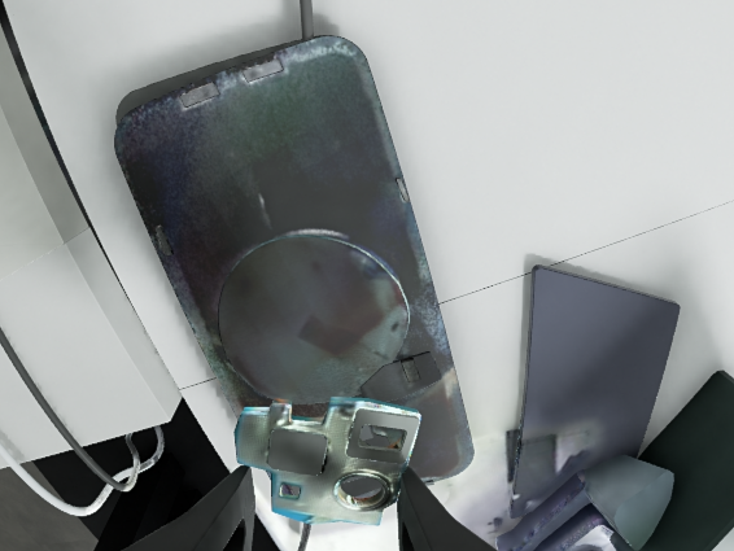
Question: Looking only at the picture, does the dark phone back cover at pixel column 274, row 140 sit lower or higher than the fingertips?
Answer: Higher

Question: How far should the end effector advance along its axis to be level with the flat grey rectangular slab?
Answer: 4.5 centimeters

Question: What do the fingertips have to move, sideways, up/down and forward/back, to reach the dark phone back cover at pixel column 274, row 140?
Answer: Left by 1.4 centimeters, up by 8.5 centimeters, forward by 4.0 centimeters

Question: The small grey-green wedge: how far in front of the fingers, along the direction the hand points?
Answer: 1.4 centimeters

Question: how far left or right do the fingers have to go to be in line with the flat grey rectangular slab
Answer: Right by 9.8 centimeters

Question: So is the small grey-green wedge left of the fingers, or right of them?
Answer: Right

